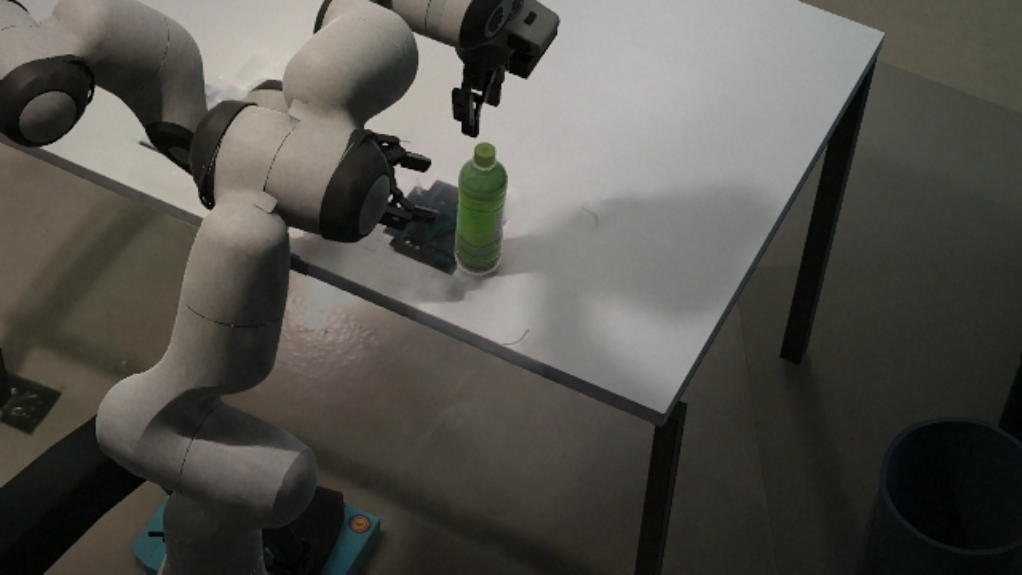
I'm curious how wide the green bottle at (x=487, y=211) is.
0.06 metres

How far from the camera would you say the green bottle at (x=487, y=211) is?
3.07 metres

